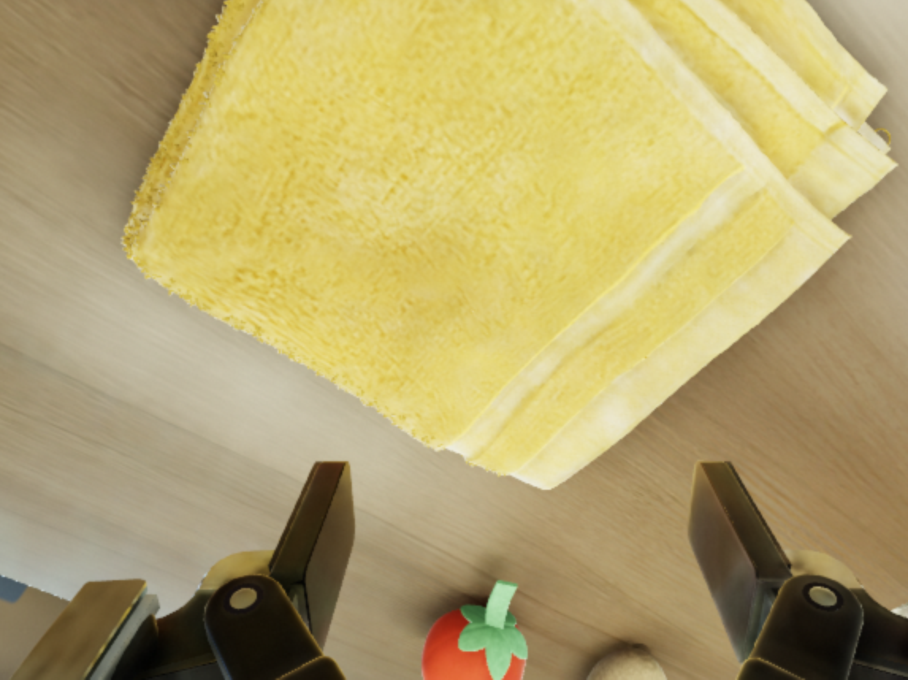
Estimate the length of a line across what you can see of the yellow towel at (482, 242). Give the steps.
Real size ~ 21.7 cm
Edges: (122, 242), (844, 242)
Size in the image = 844 - 122 = 722 px
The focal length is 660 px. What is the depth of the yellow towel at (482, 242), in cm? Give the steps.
Distance from the camera = focal length * real size / size in the image = 660 * 21.7 / 722 = 19.8 cm
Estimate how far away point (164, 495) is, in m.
0.298
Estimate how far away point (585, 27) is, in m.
0.155
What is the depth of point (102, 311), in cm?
23.9
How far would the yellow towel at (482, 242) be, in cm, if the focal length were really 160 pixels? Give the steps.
Distance from the camera = focal length * real size / size in the image = 160 * 21.7 / 722 = 4.8 cm
